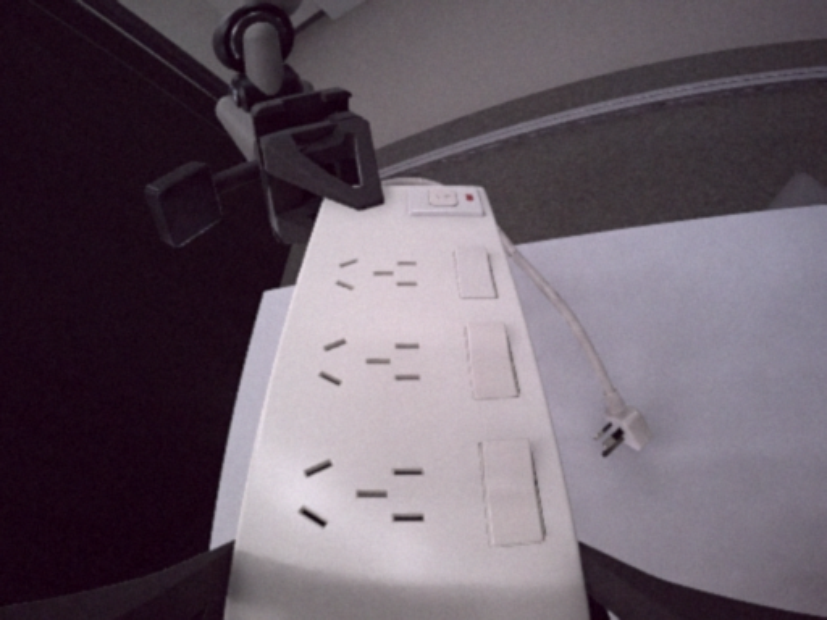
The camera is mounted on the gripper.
Operator: How far to the left or right of where the gripper is pointing is the white power cord in mm? Answer in a sentence.
Robot: It's 159 mm to the right.
Operator: what's the forward distance to the white power cord from the fingertips along the gripper's pointing direction
Report lengths in mm. Tell me briefly.
Robot: Estimated 159 mm.
